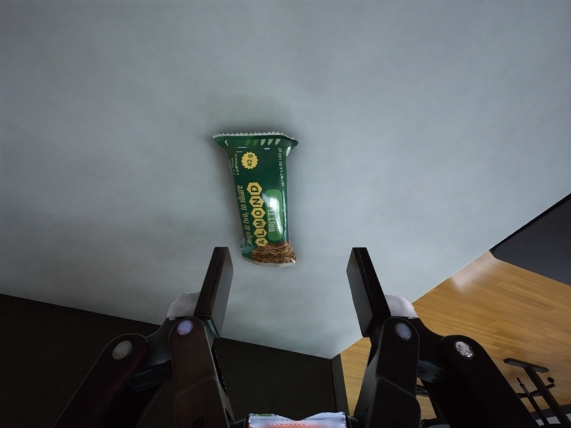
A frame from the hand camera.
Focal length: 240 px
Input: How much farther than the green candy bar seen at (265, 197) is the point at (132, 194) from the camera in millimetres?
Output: 31
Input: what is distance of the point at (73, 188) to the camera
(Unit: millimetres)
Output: 199
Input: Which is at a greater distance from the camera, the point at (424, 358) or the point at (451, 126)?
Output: point at (451, 126)
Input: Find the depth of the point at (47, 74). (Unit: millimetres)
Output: 146
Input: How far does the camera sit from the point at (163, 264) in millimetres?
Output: 261
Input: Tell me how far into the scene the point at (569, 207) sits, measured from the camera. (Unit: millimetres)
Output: 240
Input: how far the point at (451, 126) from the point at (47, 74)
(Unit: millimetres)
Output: 263
